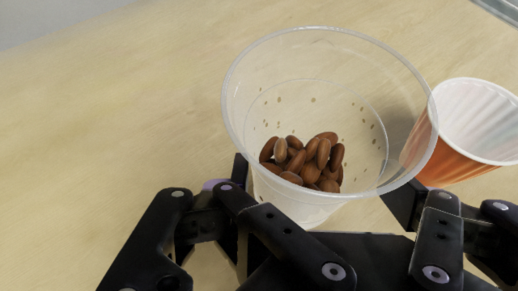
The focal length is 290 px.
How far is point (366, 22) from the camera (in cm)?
50.6
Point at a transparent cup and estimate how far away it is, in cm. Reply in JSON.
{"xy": [334, 59], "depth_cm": 17.1}
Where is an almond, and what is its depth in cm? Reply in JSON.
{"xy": [317, 146], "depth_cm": 19.3}
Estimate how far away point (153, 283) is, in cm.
7.2
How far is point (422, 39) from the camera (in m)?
0.487
